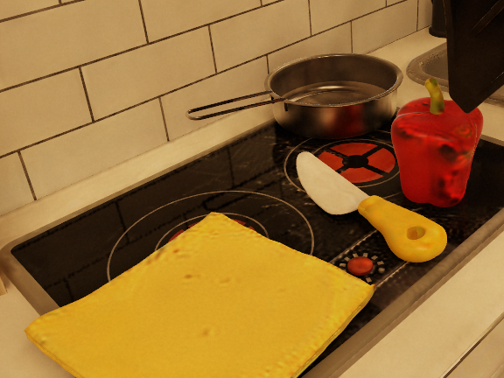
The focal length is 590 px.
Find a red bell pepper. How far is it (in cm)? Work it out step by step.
Pixel: (439, 164)
Edge pixels: (416, 202), (444, 99)
Span in the image = sqrt((444 - 416)**2 + (202 - 99)**2) = 107 px
True span ~ 5.9 cm
Distance from the camera = focal length * true span / span in the image = 590 * 5.9 / 107 = 32.5 cm
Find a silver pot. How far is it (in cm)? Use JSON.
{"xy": [326, 85], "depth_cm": 47.3}
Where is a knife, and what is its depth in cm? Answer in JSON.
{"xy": [413, 241], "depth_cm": 28.3}
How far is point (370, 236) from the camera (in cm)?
31.0
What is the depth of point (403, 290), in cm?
27.3
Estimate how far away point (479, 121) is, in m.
0.309
